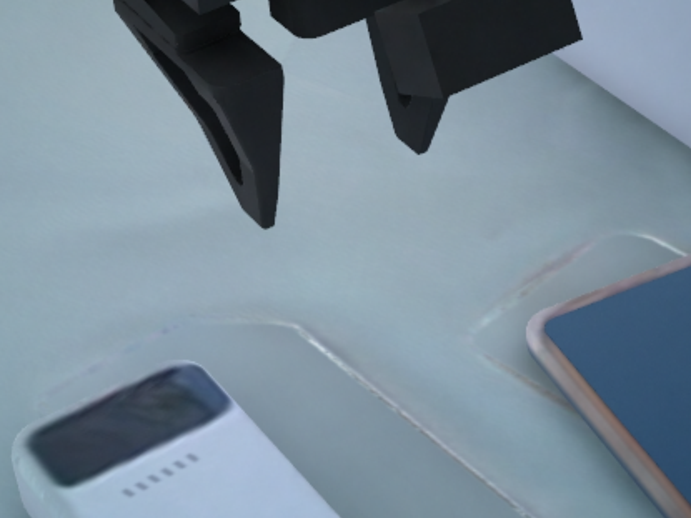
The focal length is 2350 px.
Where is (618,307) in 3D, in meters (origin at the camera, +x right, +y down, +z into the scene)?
(0.091, 0.016, 0.787)

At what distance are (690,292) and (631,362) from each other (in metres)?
0.040

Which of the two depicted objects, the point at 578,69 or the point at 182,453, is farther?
the point at 578,69

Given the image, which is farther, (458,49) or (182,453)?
(182,453)

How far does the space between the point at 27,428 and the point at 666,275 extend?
22.2cm

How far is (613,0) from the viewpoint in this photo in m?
0.872

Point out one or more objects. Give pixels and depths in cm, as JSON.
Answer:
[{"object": "blue phone", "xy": [680, 417], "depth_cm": 74.3}]

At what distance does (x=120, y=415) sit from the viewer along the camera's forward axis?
743 mm

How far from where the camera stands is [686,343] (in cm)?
76.9

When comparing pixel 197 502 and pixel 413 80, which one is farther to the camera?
pixel 197 502

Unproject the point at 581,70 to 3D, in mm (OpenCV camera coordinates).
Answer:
(92, -73, 913)

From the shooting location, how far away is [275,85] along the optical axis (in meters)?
0.640

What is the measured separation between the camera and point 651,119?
0.884m

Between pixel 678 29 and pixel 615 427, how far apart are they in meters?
0.171

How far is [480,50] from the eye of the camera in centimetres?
58.1

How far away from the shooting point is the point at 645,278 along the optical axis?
2.617 feet

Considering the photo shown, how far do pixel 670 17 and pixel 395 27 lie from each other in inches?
10.98

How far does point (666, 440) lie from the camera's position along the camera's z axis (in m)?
0.735
